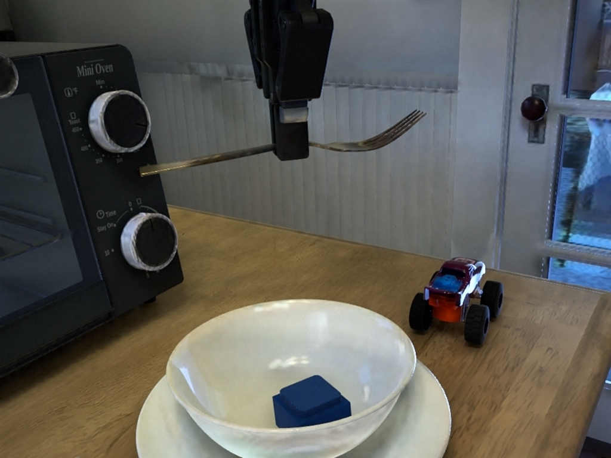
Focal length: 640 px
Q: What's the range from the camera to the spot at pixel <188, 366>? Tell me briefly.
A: 37.0 cm.
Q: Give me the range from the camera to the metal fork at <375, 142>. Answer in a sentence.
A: Its depth is about 45.9 cm.
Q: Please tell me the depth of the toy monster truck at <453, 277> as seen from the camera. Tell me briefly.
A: About 44.0 cm.
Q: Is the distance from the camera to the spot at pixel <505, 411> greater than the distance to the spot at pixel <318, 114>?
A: no
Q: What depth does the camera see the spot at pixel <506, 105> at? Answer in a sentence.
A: It's roughly 148.7 cm from the lens.
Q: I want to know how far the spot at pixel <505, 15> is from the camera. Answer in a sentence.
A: It's roughly 140.7 cm from the lens.
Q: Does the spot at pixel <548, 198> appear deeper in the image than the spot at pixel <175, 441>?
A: yes
